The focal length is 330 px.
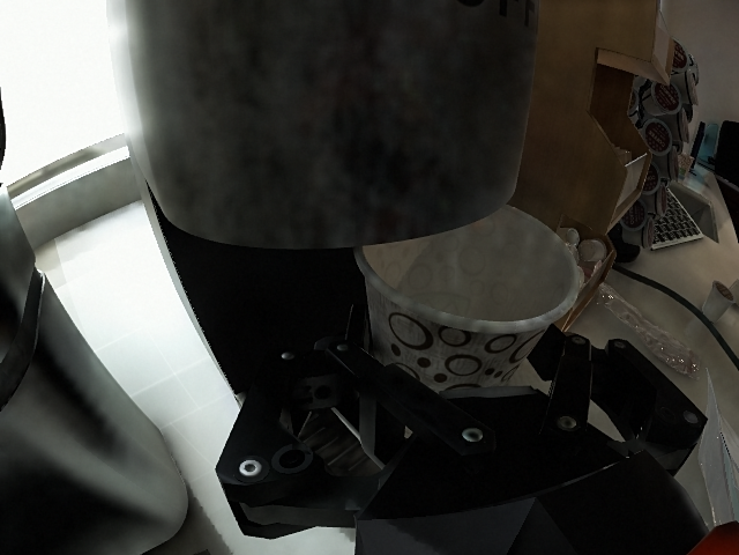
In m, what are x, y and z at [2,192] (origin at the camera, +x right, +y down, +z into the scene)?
(-0.166, -0.038, 0.080)

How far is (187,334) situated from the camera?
304 mm

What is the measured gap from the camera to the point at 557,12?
6.23 inches

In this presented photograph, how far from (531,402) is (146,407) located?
0.298 metres

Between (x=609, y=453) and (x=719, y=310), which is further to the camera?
(x=719, y=310)

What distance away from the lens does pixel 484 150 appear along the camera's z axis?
0.059 m

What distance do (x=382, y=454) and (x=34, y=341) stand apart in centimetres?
14.5

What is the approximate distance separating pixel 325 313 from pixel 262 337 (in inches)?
2.00

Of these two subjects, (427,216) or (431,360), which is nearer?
(427,216)

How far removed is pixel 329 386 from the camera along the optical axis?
108 millimetres

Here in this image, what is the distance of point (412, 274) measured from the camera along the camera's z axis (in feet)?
0.568

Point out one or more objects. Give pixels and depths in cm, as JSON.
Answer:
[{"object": "dark cable", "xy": [702, 318], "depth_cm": 25.8}, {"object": "clear plastic bag", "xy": [613, 302], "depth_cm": 31.0}]

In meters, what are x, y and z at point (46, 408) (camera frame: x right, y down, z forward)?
(-0.127, 0.051, 0.079)

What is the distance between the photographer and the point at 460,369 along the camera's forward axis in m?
0.106

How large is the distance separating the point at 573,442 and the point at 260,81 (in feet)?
0.317

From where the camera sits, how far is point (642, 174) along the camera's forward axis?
0.889ft

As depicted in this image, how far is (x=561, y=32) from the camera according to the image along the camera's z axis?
6.51 inches

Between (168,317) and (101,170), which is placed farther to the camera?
(101,170)
